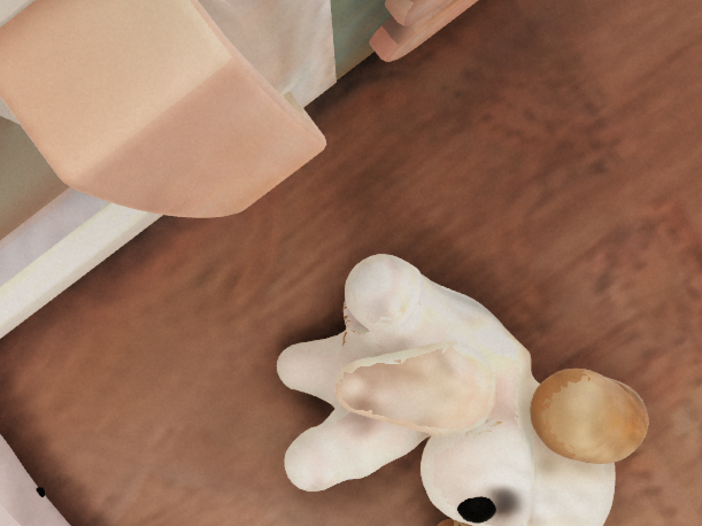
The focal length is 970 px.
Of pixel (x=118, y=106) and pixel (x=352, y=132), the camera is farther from pixel (x=352, y=132).
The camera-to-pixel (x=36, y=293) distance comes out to 183 millimeters.
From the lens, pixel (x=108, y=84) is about 84 millimeters away.
